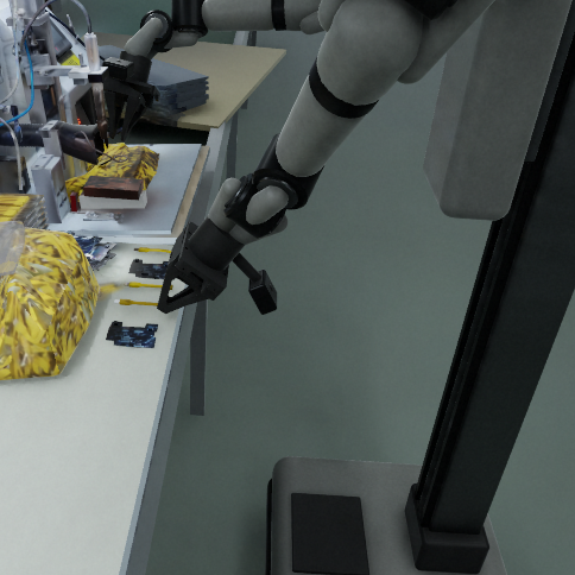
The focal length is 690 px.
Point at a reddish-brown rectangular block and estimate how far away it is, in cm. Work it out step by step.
Pixel: (90, 189)
Edges: (84, 185), (142, 189)
Span in the image = √((142 - 84)² + (189 - 185)²) = 58 px
Physical span ≈ 9.1 cm
Distance from the camera = focal length × physical span / span in the image = 690 × 9.1 / 58 = 108.3 cm
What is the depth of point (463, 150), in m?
0.848
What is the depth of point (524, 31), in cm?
76.4
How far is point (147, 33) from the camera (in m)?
1.176
